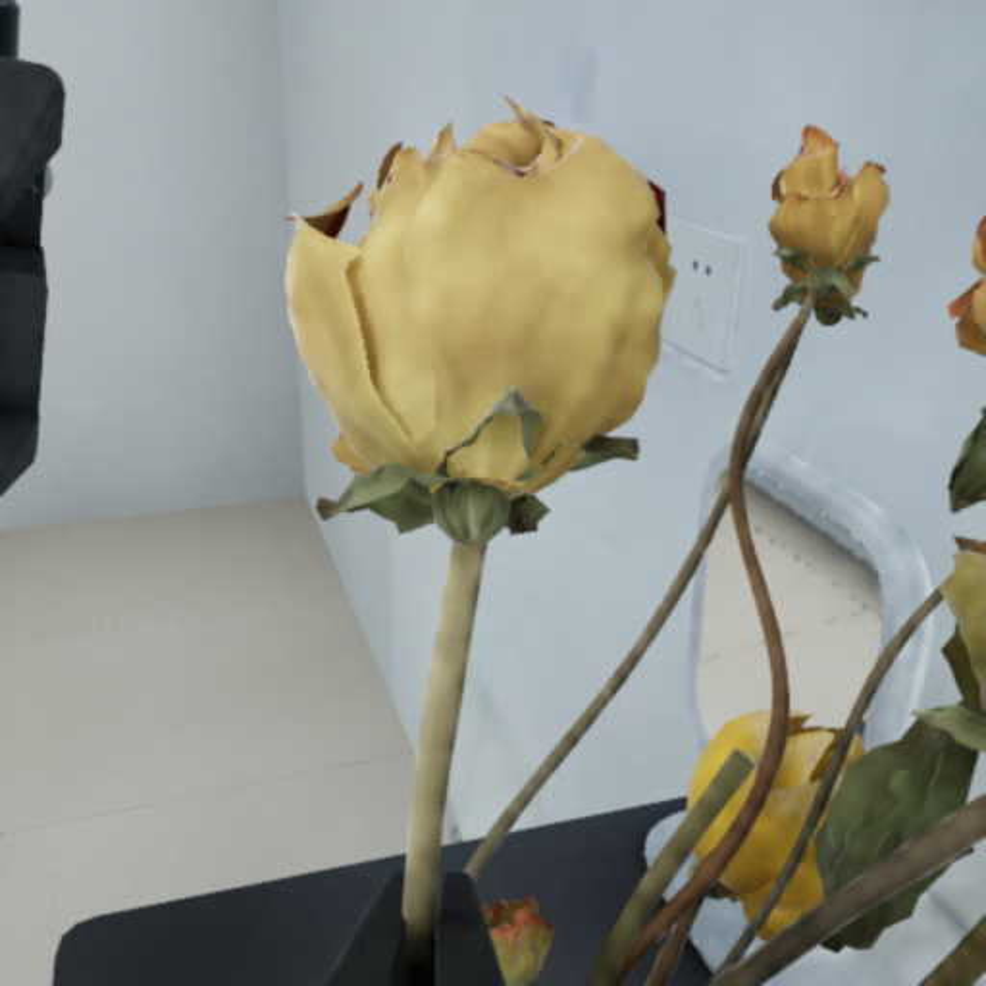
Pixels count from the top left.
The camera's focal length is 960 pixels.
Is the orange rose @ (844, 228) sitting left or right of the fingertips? right
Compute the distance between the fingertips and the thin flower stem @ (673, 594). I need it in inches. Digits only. 2.4
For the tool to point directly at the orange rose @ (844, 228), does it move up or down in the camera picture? up
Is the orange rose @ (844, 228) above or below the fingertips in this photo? above
